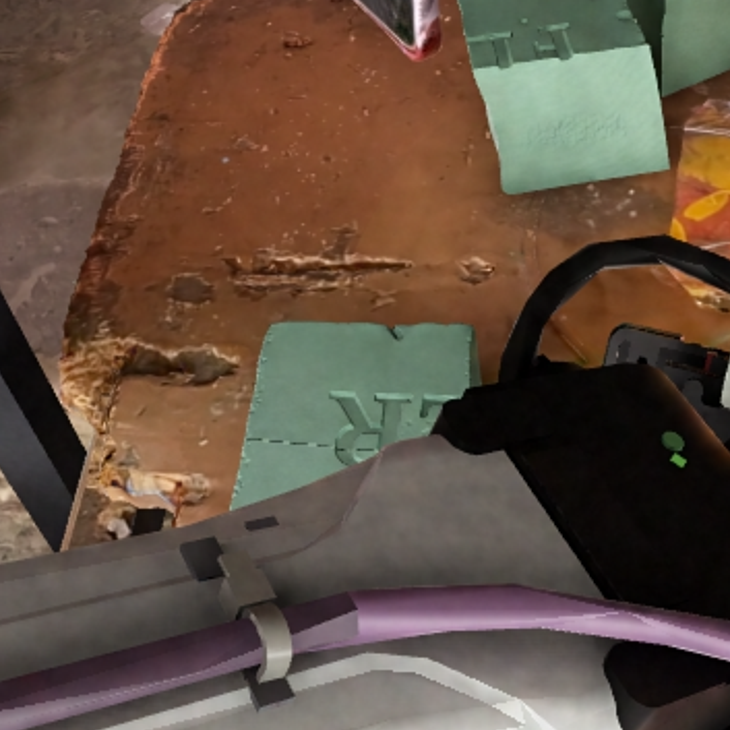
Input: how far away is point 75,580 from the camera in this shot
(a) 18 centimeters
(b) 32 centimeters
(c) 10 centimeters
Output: a
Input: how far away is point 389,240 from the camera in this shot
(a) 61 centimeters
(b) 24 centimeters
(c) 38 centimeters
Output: a
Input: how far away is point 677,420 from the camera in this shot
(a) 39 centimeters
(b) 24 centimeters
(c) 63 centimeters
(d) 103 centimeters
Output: b
